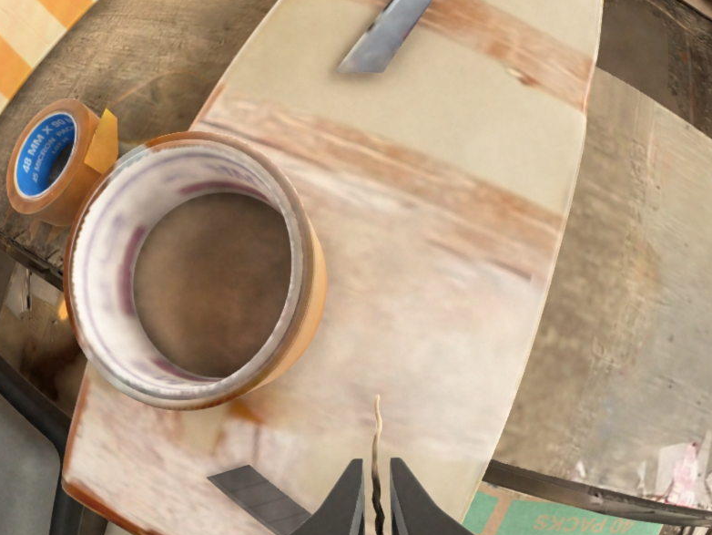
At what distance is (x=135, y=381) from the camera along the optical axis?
109 millimetres

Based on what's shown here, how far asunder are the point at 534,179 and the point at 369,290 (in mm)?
89

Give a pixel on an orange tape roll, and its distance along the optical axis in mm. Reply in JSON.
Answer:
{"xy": [142, 173], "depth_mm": 125}

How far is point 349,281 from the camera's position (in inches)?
6.11

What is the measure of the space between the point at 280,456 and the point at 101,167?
0.275 m

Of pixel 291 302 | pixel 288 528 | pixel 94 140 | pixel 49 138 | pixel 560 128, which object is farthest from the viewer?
pixel 49 138

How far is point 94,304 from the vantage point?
0.121 meters

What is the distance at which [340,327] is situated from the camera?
152 millimetres

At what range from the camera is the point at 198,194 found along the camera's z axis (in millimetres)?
158

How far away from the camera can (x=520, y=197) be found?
16.5cm

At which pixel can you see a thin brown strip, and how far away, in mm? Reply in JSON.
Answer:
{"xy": [376, 503], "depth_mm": 95}

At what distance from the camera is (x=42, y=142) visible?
0.943 feet

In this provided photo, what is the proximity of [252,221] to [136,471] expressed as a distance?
12.0 centimetres

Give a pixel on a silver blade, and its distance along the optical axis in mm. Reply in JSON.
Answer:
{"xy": [403, 7], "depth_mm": 175}

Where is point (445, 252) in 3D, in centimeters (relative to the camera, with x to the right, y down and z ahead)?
(3.6, -0.6, 15.9)

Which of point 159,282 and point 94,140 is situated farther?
point 94,140

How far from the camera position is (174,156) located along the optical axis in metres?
0.123

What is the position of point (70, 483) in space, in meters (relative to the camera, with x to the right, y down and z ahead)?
(-0.136, 0.100, 0.139)

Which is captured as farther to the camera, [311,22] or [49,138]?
[49,138]

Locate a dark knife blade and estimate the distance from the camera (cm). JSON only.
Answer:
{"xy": [264, 510], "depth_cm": 14.0}

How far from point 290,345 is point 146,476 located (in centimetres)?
10.4
